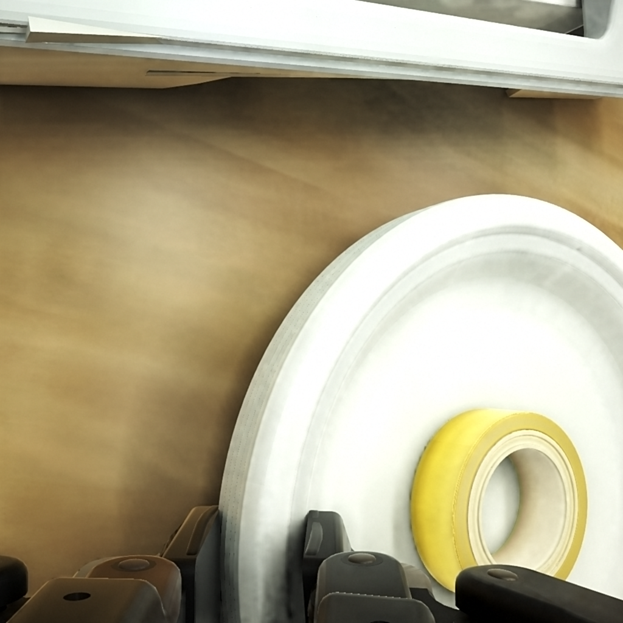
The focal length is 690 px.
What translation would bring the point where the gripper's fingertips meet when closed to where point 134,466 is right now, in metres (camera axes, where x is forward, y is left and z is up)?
(0.012, 0.029, 0.017)

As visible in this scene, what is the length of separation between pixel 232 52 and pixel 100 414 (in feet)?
0.256

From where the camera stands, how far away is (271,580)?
0.403 feet

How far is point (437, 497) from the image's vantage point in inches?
5.96

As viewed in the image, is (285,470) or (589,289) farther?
(589,289)

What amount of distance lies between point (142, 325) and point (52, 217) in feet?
0.097

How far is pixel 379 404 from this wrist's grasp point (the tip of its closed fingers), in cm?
4.2

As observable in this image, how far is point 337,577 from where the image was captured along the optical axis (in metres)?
0.087

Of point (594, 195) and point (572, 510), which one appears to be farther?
point (594, 195)

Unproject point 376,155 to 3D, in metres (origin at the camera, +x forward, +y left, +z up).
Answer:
(0.191, -0.018, 0.043)

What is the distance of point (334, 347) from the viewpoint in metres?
0.133

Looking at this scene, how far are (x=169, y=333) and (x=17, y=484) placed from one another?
4.4 cm

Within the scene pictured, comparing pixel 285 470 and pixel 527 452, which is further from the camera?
pixel 527 452

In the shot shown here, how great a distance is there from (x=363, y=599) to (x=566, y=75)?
0.453 feet

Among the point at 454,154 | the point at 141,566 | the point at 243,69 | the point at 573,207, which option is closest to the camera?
the point at 141,566

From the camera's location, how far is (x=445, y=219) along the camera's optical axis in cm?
15.0

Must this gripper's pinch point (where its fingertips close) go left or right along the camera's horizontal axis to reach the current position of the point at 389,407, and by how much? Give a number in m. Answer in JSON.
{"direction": "right", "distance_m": 0.027}

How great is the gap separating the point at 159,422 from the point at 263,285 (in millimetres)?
41

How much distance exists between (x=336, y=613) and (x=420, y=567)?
10.2 centimetres

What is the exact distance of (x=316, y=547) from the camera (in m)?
0.108

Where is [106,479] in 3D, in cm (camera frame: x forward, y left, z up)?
(14.6, 4.3, -3.5)

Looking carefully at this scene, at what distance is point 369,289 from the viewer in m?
0.138

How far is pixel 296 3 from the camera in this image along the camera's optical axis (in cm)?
12.1

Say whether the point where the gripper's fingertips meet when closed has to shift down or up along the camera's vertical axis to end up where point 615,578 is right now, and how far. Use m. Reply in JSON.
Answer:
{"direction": "down", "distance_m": 0.025}

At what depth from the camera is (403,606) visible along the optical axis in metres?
0.068

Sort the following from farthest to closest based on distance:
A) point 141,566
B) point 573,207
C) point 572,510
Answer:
point 573,207 > point 572,510 > point 141,566

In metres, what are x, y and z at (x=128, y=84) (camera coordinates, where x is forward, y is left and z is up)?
(0.150, 0.040, 0.049)
